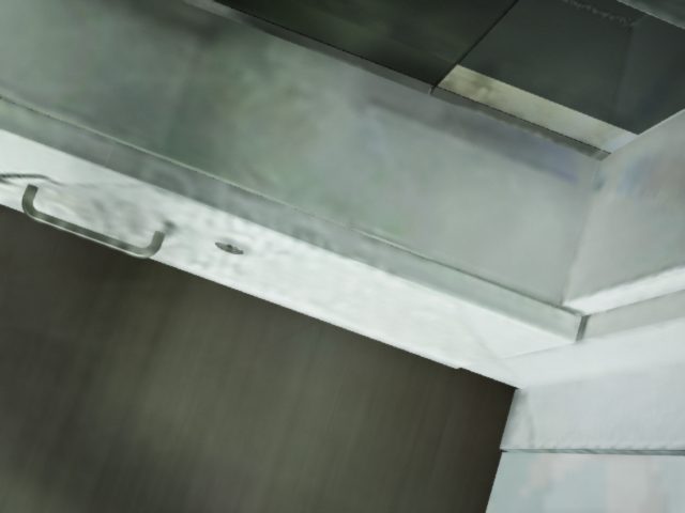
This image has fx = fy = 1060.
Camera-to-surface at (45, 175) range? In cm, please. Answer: Looks like 75.8 cm.
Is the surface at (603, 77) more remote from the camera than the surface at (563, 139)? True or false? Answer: False
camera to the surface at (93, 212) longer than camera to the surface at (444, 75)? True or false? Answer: True
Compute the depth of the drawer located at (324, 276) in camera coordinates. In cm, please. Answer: The camera is 78.4 cm from the drawer located at (324, 276).
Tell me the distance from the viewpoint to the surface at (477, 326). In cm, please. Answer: Around 78.3 cm.
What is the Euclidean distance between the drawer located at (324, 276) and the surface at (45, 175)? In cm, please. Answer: About 21.4 cm apart.
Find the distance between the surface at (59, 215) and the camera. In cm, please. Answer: I'd estimate 88.0 cm.
